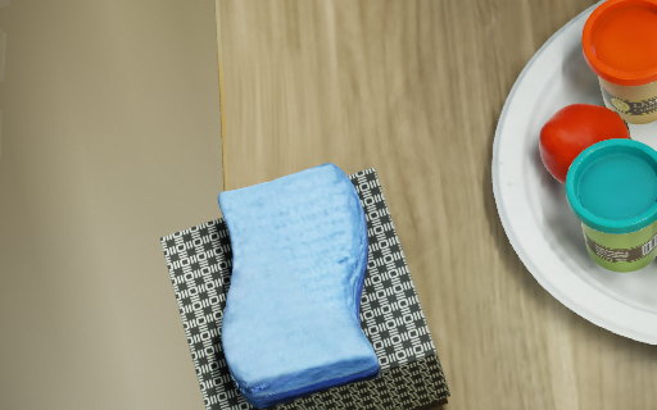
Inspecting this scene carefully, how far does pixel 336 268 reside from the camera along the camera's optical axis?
1110mm

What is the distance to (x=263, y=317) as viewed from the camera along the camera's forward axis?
1.100 metres

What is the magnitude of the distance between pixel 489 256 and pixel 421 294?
39 mm

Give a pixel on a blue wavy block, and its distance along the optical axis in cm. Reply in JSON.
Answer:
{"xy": [277, 291], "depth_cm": 110.6}

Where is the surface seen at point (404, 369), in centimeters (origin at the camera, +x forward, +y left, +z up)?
(110.7, -3.6, -7.7)

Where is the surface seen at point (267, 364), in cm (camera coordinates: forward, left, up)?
(108.6, 2.8, -7.3)

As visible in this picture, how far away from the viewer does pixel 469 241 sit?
1197 millimetres

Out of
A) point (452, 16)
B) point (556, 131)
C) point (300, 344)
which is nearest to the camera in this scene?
point (300, 344)

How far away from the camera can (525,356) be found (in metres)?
1.159

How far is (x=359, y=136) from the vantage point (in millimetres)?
1240

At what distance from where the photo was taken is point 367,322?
1.116 meters

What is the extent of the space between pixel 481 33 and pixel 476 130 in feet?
0.197

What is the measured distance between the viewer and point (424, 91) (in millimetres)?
1246

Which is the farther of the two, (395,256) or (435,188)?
(435,188)

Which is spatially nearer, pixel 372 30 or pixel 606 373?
pixel 606 373

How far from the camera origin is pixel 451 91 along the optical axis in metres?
1.243

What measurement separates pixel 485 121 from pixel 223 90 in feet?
0.475

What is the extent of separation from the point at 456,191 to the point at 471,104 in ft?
0.173
